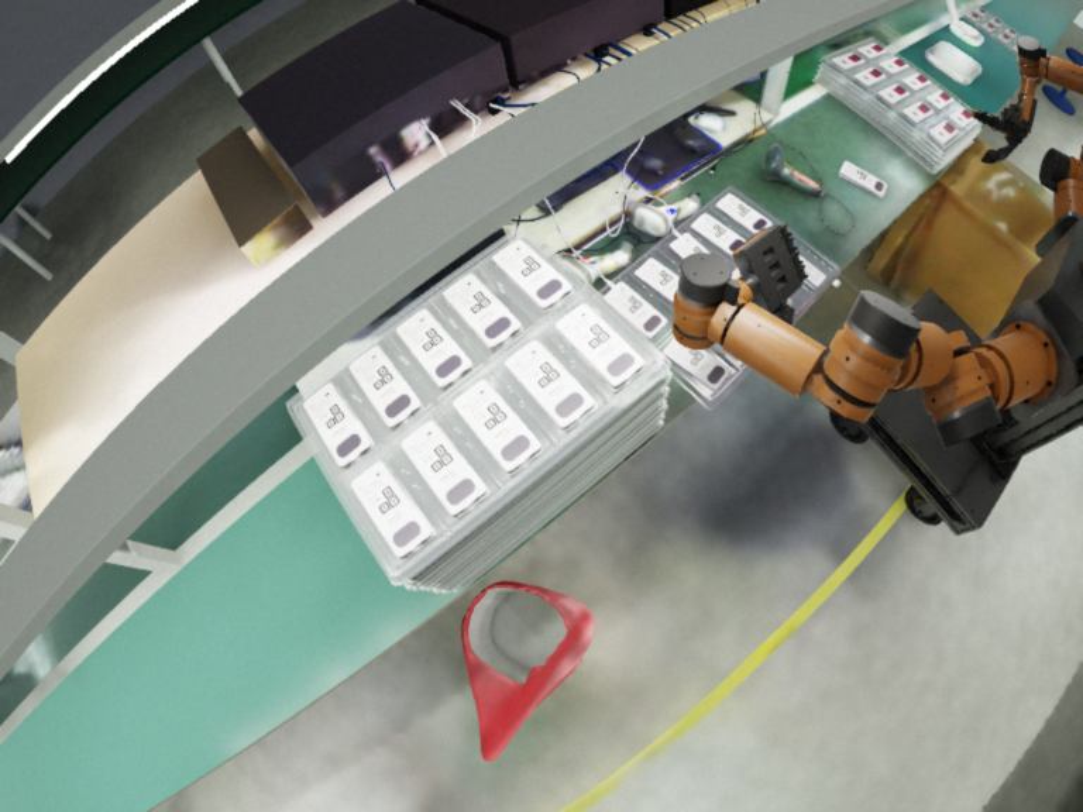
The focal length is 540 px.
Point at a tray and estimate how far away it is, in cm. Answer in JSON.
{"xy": [440, 540], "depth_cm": 70.1}
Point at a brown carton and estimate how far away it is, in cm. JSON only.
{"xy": [246, 171], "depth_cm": 76.0}
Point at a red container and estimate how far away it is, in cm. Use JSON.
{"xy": [518, 704], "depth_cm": 123.4}
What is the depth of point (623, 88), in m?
0.424
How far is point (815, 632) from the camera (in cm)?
149.5
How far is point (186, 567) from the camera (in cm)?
104.0
